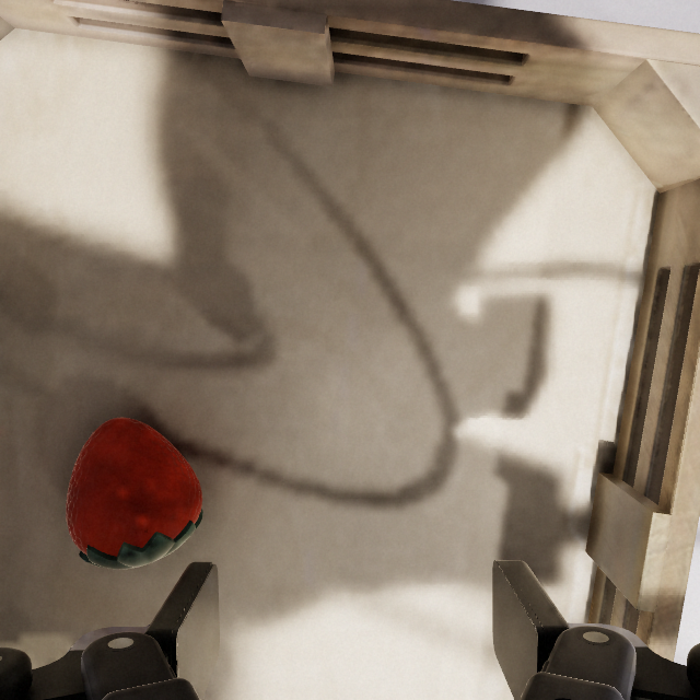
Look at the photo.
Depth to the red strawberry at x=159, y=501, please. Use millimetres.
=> 223
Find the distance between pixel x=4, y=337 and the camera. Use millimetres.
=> 256
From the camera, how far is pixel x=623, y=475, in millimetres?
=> 246
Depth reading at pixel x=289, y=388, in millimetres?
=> 255
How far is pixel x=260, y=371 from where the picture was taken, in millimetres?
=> 255
